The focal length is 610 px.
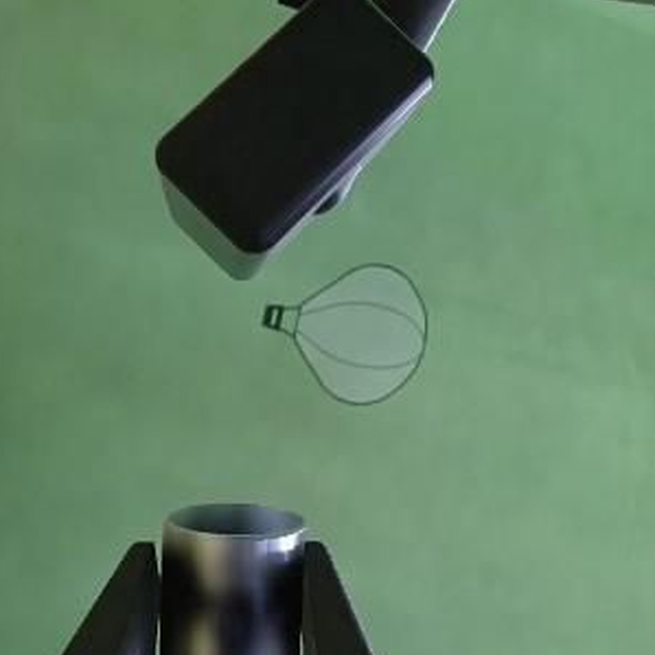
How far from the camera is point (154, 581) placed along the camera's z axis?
9.7 centimetres

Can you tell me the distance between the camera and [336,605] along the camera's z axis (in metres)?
0.084

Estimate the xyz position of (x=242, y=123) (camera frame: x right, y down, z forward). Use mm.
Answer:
(-12, -29, 84)

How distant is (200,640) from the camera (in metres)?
0.089

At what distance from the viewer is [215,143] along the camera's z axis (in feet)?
0.272

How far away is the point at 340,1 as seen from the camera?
8.7 centimetres

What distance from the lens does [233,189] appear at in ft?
0.273

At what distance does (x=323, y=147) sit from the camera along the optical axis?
8.6 cm

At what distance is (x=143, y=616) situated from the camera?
3.50 inches

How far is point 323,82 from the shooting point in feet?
0.283

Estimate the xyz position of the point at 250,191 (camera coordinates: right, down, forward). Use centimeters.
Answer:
(-1.1, -1.9, 8.4)
